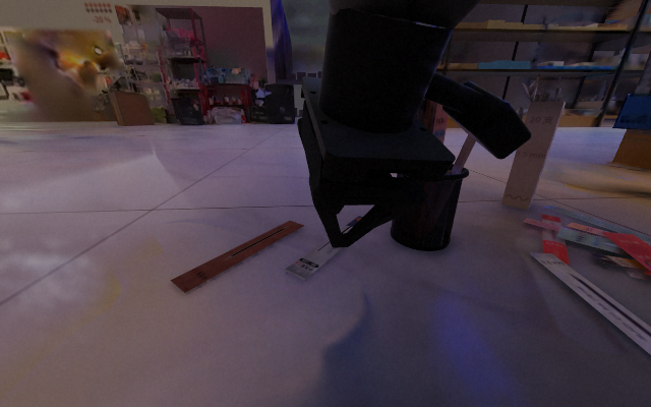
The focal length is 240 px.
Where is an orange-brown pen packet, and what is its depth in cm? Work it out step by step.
Pixel: (240, 254)
Edges: (177, 286), (301, 224)
Size in the image = sqrt((301 - 177)^2 + (286 - 224)^2) = 139 px
Actual size ≈ 18.0 cm
Depth = focal length * actual size / size in the image = 240 * 18.0 / 139 = 31.1 cm
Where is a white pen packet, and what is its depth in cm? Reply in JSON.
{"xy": [617, 316], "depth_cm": 20.4}
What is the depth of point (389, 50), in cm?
9.4
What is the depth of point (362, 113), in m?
0.113
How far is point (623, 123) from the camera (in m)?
0.748
